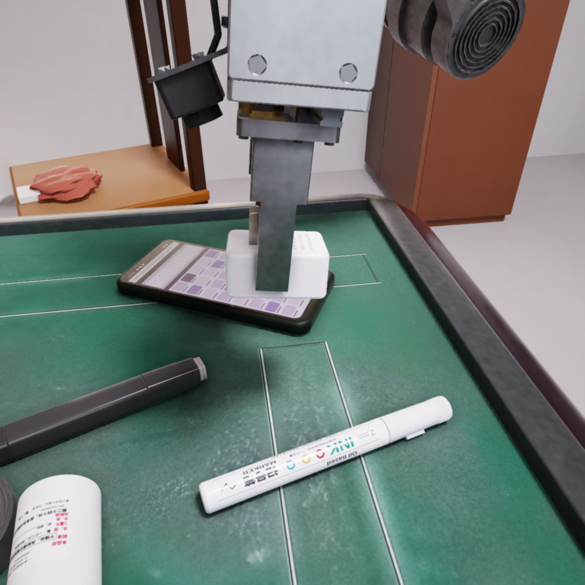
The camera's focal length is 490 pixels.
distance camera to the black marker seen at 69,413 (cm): 27.1
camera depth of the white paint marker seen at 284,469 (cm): 24.4
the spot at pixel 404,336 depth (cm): 34.9
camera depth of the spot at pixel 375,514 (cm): 23.9
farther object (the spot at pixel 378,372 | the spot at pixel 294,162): spot at pixel 378,372
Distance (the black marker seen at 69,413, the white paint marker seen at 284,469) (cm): 12.4
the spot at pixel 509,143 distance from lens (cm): 191.2
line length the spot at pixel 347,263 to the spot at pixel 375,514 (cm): 23.4
